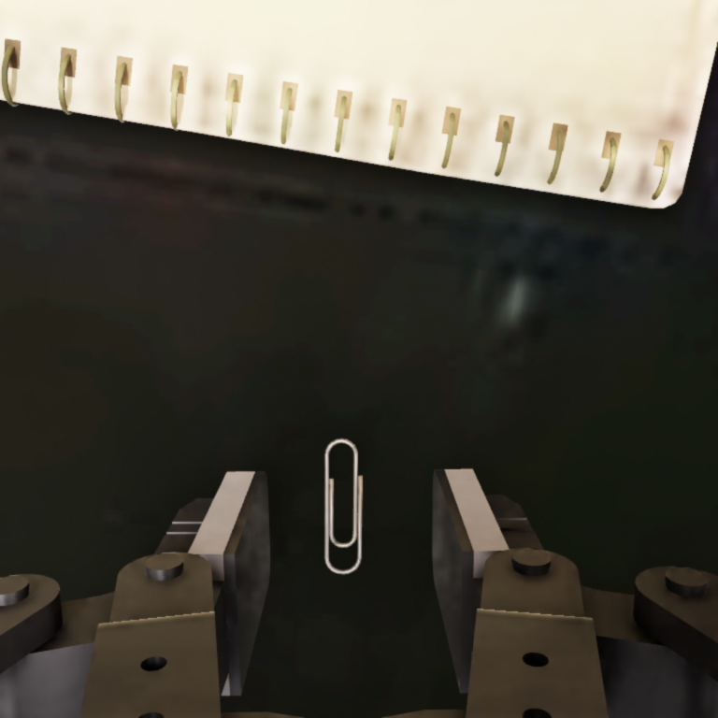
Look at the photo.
<question>How far must the fingertips go to be at the silver paper clip at 327,497? Tell me briefly.</question>
<answer>My estimate: 1.6 cm.</answer>
<question>How far must the fingertips go to be at the point at 526,144? Tell me briefly.</question>
<answer>My estimate: 7.4 cm.</answer>
<question>How far must the fingertips go to be at the point at 128,52? Tell me briefly.</question>
<answer>My estimate: 9.0 cm.</answer>
<question>How far must the fingertips go to be at the point at 423,169? Tell me briefly.</question>
<answer>My estimate: 6.5 cm.</answer>
